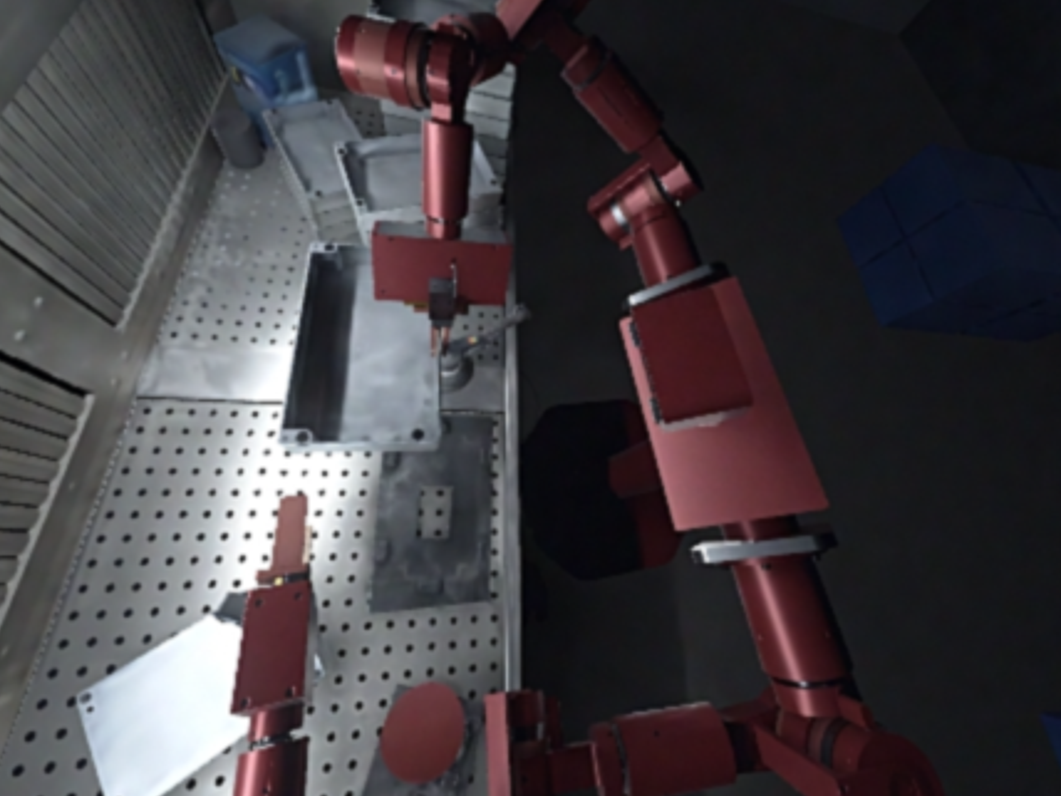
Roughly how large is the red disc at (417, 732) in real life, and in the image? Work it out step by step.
Physical span ≈ 12.1 cm
Opposite edges: (382, 732), (462, 732)
Apparent span = 462 - 382 = 80 px
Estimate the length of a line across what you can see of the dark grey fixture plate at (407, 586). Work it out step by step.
Physical span ≈ 20.6 cm
Opposite edges: (376, 513), (490, 516)
Apparent span = sqrt((490 - 376)^2 + (516 - 513)^2) = 114 px
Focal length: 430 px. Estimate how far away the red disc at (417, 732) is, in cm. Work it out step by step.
Distance from the camera = focal length * physical span / apparent span = 430 * 12.1 / 80 = 65.0 cm
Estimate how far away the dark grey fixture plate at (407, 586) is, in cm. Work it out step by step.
Distance from the camera = focal length * physical span / apparent span = 430 * 20.6 / 114 = 77.7 cm
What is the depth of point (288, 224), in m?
0.990
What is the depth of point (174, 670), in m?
0.577
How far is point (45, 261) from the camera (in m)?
0.587
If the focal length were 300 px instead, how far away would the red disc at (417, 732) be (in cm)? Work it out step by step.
Distance from the camera = focal length * physical span / apparent span = 300 * 12.1 / 80 = 45.4 cm
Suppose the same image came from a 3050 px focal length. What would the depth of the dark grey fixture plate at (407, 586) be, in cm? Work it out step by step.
Distance from the camera = focal length * physical span / apparent span = 3050 * 20.6 / 114 = 551.1 cm
